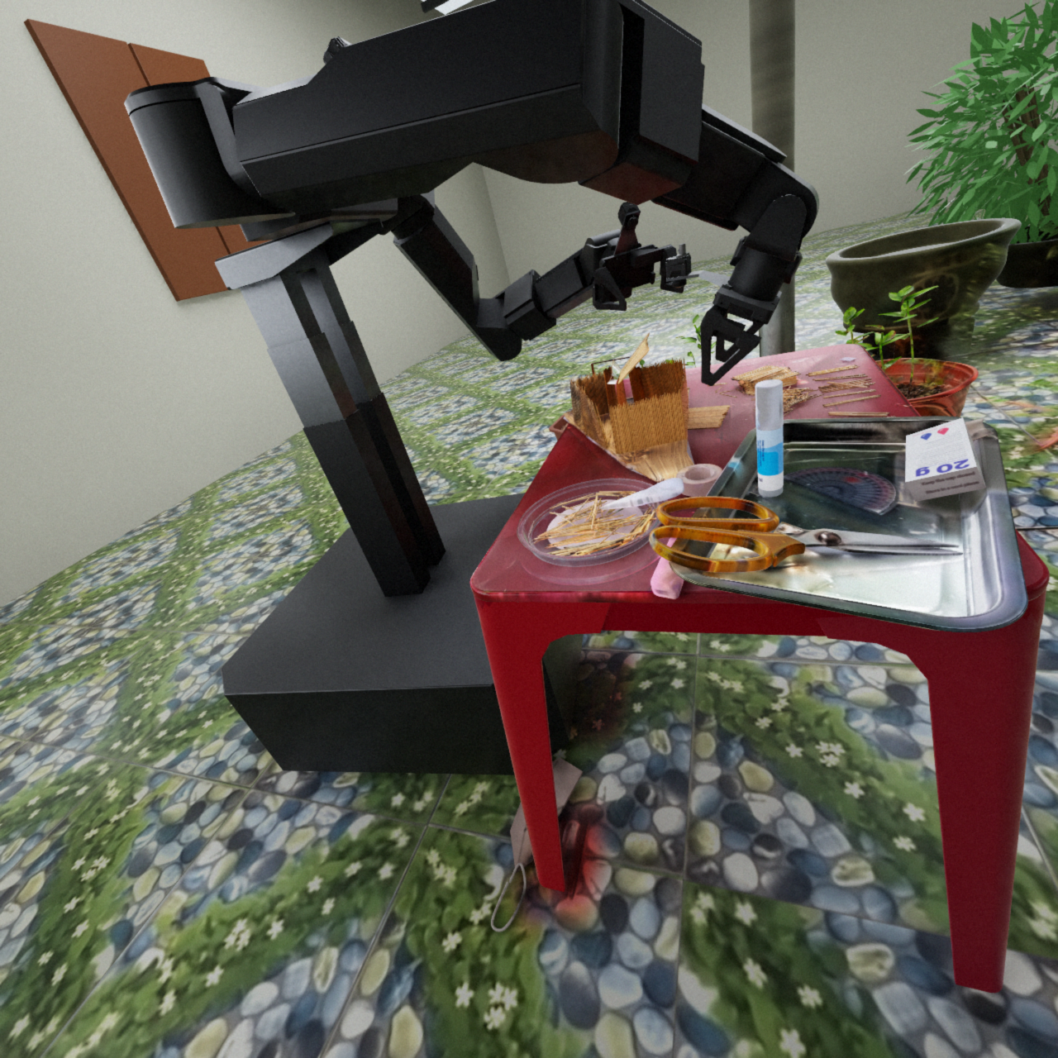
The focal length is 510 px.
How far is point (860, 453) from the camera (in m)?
0.509
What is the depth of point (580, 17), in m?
0.338
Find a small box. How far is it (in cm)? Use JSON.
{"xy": [928, 459], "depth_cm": 42.0}
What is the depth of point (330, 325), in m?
0.822
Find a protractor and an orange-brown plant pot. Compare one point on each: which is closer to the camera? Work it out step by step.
Protractor: at (866, 488), depth ≈ 45.2 cm
Orange-brown plant pot: at (951, 386), depth ≈ 122.4 cm
Comparison: 45.2 < 122.4
Closer to the camera: protractor
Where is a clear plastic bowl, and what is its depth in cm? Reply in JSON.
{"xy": [566, 493], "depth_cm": 57.3}
